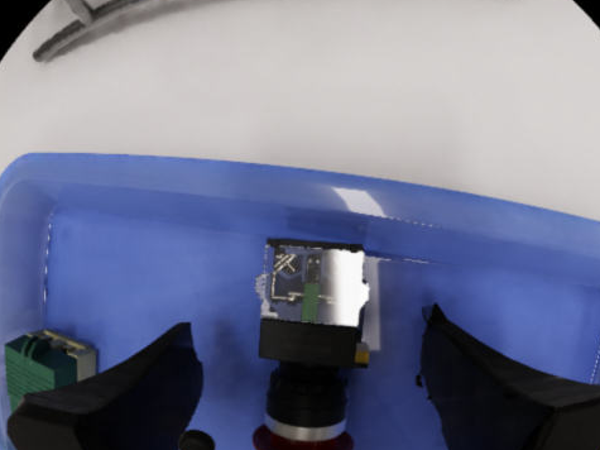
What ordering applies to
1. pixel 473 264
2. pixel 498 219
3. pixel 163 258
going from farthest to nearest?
1. pixel 163 258
2. pixel 473 264
3. pixel 498 219

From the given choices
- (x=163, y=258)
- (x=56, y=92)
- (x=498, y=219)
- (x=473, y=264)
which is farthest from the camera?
(x=56, y=92)

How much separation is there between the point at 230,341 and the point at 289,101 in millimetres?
103

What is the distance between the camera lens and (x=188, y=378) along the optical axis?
10.4 centimetres

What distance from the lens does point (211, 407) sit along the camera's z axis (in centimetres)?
14.8

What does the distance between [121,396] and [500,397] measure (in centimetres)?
7.7

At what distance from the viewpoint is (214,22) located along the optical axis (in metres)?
0.162

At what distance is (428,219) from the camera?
0.357 feet

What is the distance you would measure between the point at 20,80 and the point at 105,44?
7.5 centimetres

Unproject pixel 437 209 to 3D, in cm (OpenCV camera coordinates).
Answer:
(4.1, -0.5, 10.8)

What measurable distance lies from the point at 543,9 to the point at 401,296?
6.09 inches

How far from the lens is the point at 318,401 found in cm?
10.9

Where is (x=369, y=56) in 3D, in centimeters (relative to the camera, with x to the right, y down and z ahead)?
(2.9, -7.2, 14.8)

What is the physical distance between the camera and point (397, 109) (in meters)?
0.145

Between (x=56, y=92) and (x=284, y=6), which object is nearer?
(x=284, y=6)

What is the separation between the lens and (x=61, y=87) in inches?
7.01

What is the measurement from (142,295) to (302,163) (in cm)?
9.1

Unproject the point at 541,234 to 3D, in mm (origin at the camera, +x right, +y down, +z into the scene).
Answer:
(76, 2, 102)

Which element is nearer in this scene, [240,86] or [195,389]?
[195,389]

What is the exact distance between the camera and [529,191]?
0.134 metres

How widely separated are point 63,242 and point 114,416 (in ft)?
0.460

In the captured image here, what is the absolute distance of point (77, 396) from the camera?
61mm

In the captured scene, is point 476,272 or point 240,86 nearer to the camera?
point 476,272
